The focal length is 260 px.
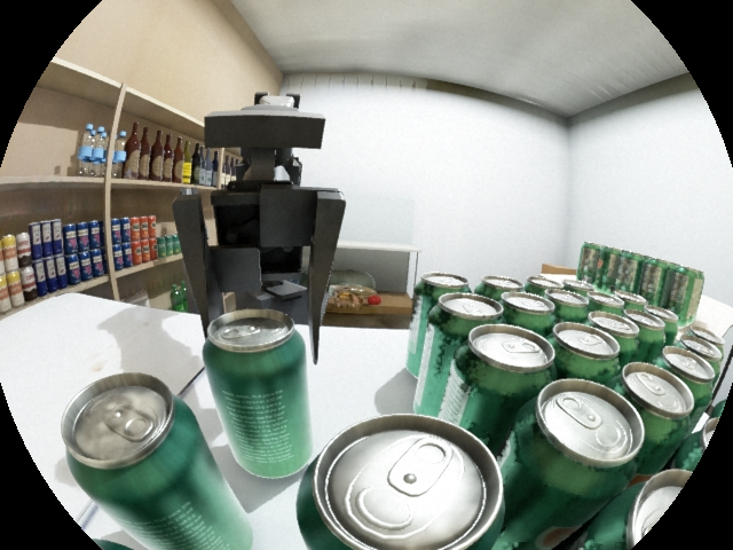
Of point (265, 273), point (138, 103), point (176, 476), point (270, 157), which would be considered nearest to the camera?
point (176, 476)

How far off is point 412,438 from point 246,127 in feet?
0.671

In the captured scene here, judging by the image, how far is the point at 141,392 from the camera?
7.3cm

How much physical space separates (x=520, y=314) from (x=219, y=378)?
0.221 m

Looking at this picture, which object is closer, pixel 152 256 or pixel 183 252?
pixel 183 252

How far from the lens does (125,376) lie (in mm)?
76

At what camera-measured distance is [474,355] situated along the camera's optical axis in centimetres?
12.7

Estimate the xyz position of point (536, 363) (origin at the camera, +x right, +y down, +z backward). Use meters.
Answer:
(0.090, 0.047, -0.114)

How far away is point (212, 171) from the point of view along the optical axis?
159.0 cm

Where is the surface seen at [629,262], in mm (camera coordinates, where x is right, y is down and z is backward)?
(575, -26, -369)

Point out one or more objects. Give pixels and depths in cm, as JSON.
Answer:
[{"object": "reddish-brown glass bottle", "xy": [179, 166], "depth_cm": 117.1}, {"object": "green can", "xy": [266, 405], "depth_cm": 12.4}]

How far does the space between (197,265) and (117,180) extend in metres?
1.204

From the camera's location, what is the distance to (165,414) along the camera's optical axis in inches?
2.68

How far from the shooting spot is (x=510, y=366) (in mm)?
109

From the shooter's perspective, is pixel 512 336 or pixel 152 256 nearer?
pixel 512 336

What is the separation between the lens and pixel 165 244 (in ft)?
3.828

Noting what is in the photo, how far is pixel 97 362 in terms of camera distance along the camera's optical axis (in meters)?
0.211

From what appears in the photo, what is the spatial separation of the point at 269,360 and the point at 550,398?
0.138m
